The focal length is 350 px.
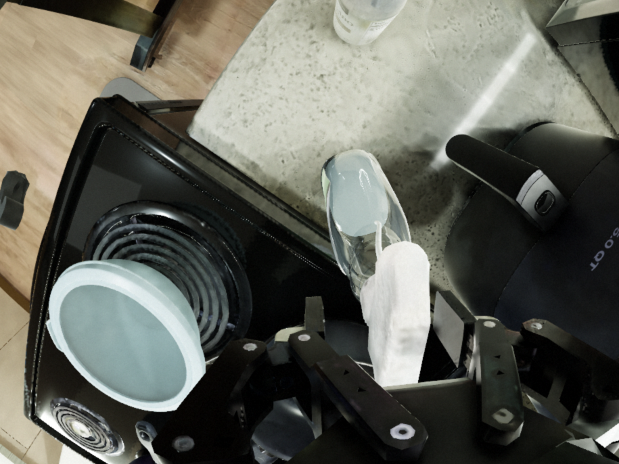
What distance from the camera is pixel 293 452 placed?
37.5cm

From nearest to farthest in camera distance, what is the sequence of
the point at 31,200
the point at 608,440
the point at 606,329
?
1. the point at 608,440
2. the point at 606,329
3. the point at 31,200

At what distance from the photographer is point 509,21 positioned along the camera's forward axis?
30.9 centimetres

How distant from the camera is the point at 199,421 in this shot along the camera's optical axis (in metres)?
0.075

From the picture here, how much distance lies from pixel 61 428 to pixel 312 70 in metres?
0.820

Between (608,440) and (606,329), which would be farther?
(606,329)

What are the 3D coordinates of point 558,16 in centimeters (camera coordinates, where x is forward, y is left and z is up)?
(25.9, -27.0, 23.6)

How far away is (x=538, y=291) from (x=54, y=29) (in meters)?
1.789

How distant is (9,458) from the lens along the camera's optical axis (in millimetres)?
822

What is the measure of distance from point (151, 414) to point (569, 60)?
797 mm

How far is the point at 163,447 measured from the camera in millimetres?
64

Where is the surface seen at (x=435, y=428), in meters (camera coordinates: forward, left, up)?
(0.072, -0.030, -0.048)

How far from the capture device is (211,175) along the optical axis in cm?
33.6

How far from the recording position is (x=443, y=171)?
0.380 meters

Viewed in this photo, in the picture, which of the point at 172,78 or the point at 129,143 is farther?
the point at 172,78

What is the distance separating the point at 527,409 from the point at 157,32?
125.5 cm

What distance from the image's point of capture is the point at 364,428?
0.226ft
